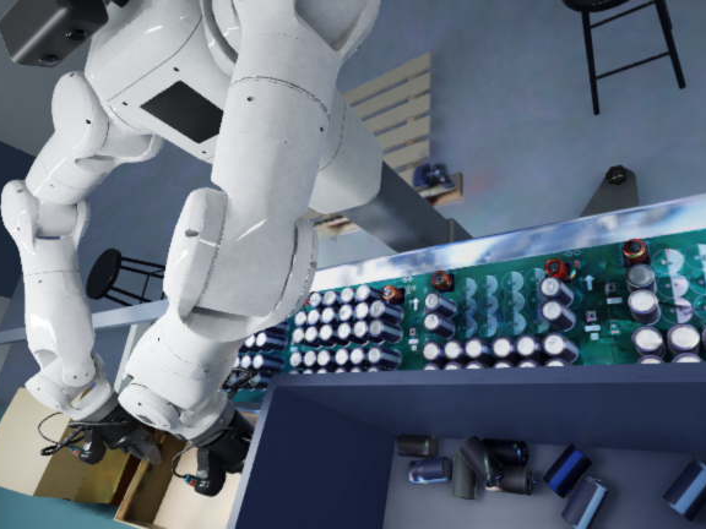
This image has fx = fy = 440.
- How far does pixel (608, 5) lie from the point of view of this shot, in mm? Digits only.
= 1161
- Give an estimate of the distance between pixel (353, 452) and the dark blue capacitor at (568, 461). In mm, please. Digits only.
= 308
- Would you say pixel (595, 385) is behind the dark blue capacitor at (568, 461), depth-wise, from the camera's view?
= no
- What's farther from the viewpoint: pixel (347, 311) or pixel (343, 391)?
= pixel (347, 311)
- Which is the more distant of pixel (353, 452) and pixel (454, 250)?
= pixel (454, 250)
- Along the viewing direction, how far away is pixel (364, 178), in mm? Digits only.
= 725
